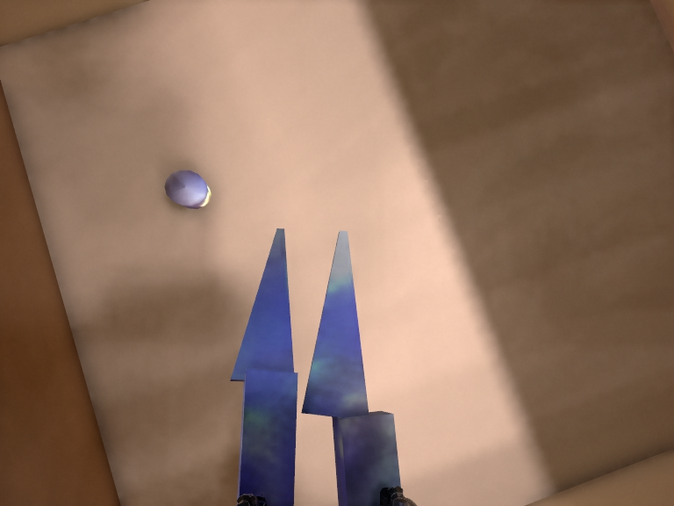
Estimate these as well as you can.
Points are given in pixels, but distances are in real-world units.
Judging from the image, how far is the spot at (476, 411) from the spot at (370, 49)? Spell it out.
one hundred seventy-two millimetres

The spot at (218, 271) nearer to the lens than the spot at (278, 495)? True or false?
false

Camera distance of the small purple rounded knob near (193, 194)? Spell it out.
two hundred fifty-seven millimetres

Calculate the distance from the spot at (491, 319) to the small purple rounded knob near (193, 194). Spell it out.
one hundred forty-one millimetres

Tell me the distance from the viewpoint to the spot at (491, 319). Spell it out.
two hundred sixty-five millimetres

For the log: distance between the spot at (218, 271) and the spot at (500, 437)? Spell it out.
one hundred forty-two millimetres

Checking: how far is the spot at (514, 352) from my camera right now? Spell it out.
two hundred sixty-three millimetres

